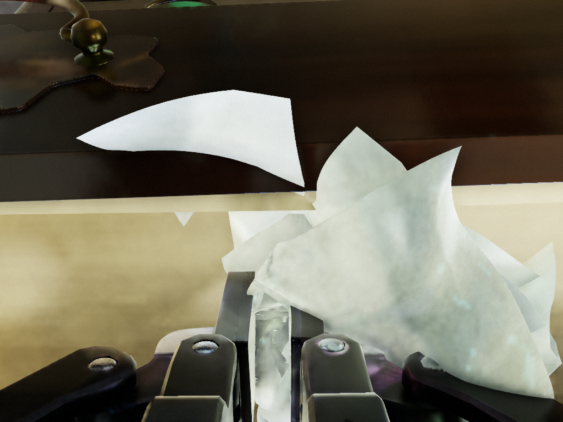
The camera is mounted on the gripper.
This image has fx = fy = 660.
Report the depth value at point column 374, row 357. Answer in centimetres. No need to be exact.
13 centimetres
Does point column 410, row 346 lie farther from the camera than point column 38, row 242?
nope
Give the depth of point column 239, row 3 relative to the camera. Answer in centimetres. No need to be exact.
52 centimetres
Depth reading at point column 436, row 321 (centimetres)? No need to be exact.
11 centimetres
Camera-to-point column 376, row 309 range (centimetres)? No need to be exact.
12 centimetres
